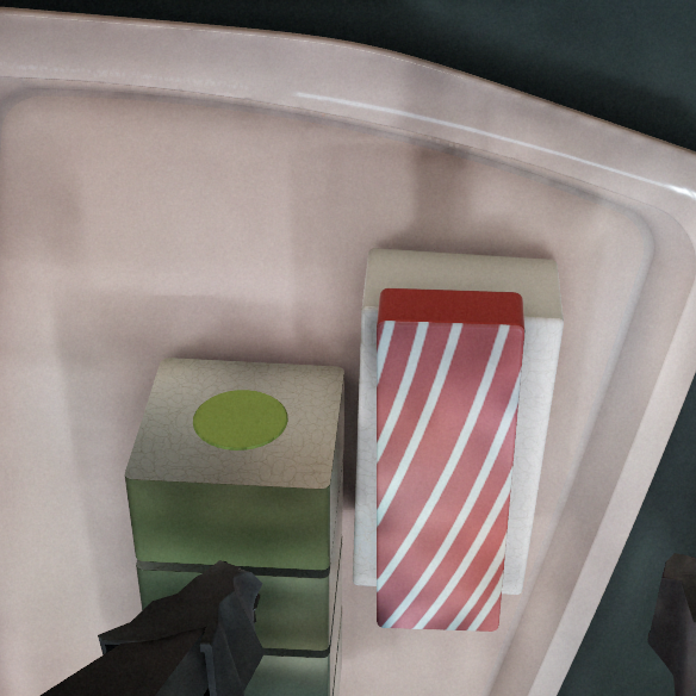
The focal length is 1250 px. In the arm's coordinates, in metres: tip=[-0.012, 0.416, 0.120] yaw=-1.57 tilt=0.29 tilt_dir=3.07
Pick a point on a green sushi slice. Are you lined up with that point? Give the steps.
Green sushi slice: at (271, 464)
Spot straight below the gripper: (458, 454)
Error right in the picture ≈ -0.035 m
Error up in the picture ≈ -0.005 m
Picture right, in the arm's axes = (cos(yaw), sin(yaw)) = (cos(-1.57), sin(-1.57)) = (0.001, -1.000)
Picture up, in the arm's axes = (-sin(yaw), cos(yaw)) = (1.000, 0.001)
Move = error right × picture right + error up × picture up = -0.035 × (0.001, -1.000) + (-0.005) × (1.000, 0.001) = (-0.005, 0.035) m
Goal = tip + move = (-0.012, 0.416) + (-0.005, 0.035) = (-0.017, 0.451) m
Distance to move = √((-0.005)² + 0.035²) = 0.035 m
Lined up (within 0.02 m)? 0.035 ≥ 0.02, so no
